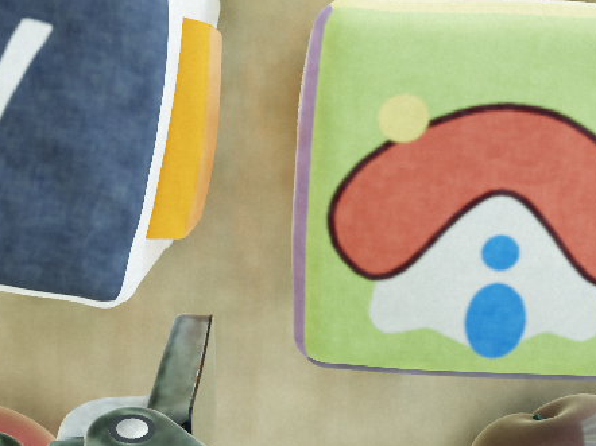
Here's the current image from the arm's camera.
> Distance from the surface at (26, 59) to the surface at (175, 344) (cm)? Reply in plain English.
About 7.1 centimeters apart.
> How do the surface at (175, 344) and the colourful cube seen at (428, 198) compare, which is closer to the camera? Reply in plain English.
Should be the surface at (175, 344).
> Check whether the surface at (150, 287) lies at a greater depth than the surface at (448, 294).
Yes
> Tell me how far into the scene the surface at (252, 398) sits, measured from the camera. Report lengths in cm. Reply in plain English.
I'd say 27.0 centimeters.
